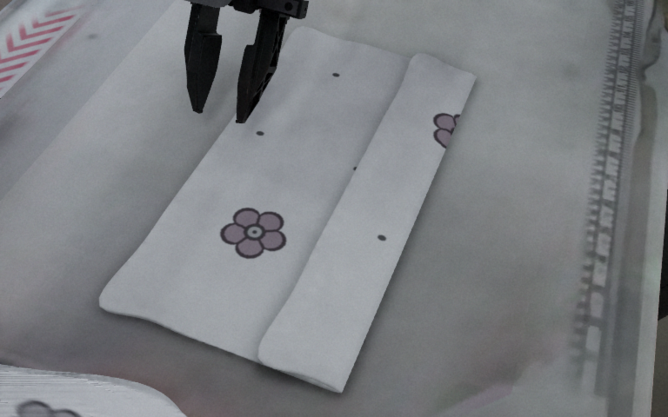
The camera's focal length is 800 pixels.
1. From this vantage point, how far off is pixel 308,94?
1) 598mm
2) 1117mm
3) 2084mm
1) 598mm
2. In three-dimensional space, how far apart are pixel 515,175 and pixel 347,266?
1) 466mm
2) 265mm
3) 86mm
4) 151mm
4) 151mm
3. distance from pixel 308,94 to pixel 489,334?
1) 233mm
2) 532mm
3) 352mm
1) 233mm
4. Does the camera see pixel 306,415 from a shorter distance than pixel 149,218?
1) No
2) Yes
2) Yes
5. At what distance from the camera does pixel 18,321 appear?
1) 452mm
2) 1998mm
3) 950mm
1) 452mm
6. between pixel 515,175 and pixel 347,266 which is further from camera
1) pixel 515,175
2) pixel 347,266
1) pixel 515,175
